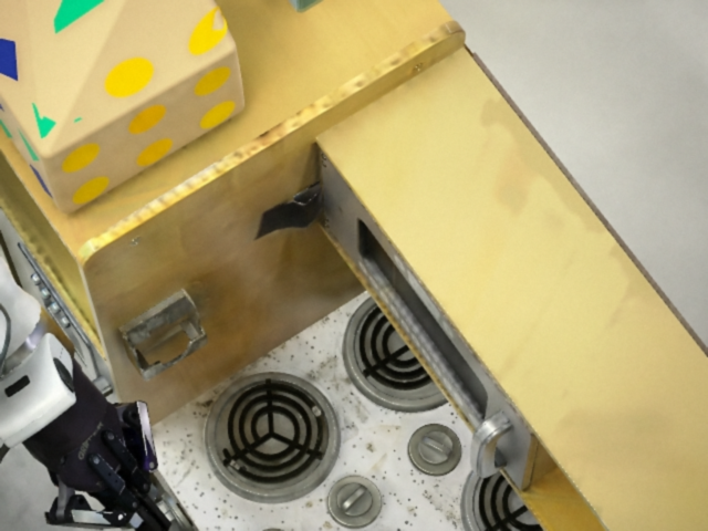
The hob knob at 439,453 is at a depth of 2.30 meters.
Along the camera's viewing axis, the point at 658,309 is 1.92 meters out.
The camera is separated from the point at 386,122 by 1.98 meters.
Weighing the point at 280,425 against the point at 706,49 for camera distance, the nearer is the point at 280,425.
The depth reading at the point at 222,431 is 2.31 meters.
